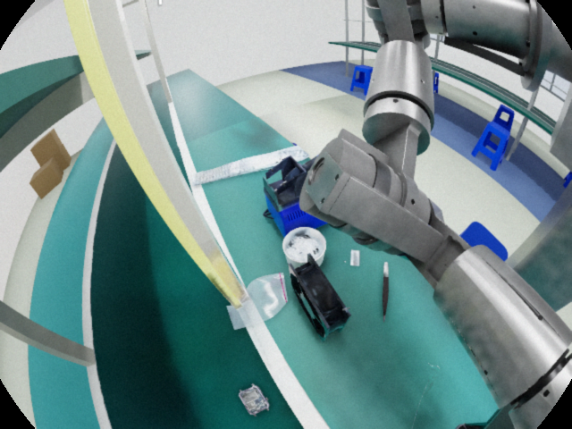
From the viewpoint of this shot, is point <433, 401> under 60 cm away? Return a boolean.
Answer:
True
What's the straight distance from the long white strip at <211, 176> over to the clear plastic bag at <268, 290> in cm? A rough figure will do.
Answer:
distance from the long white strip at <211, 176> to the clear plastic bag at <268, 290> is roughly 43 cm
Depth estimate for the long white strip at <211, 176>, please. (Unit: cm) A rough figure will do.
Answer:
Along the camera's viewing axis, the long white strip at <211, 176> is 70 cm out.
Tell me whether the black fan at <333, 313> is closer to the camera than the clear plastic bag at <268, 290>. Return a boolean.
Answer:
True
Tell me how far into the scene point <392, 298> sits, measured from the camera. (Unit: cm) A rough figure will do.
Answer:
From the lens, point <392, 298> is about 40 cm away.
